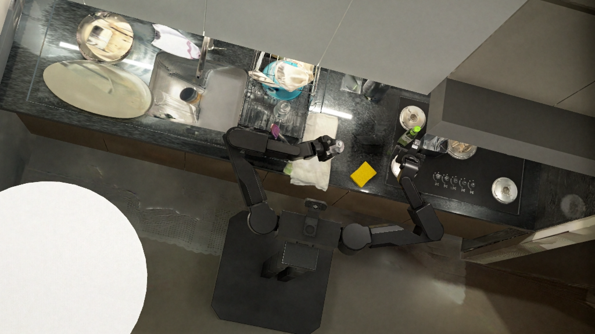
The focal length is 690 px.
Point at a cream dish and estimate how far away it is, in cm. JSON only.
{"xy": [101, 87], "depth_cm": 315.3}
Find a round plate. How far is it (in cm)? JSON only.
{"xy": [118, 49], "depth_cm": 317.1}
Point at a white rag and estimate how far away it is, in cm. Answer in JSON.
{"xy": [182, 44], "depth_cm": 327.4}
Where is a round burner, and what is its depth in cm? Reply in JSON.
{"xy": [499, 192], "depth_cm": 336.1}
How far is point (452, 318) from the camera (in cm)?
414.1
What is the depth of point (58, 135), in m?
3.748
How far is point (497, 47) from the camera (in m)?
2.206
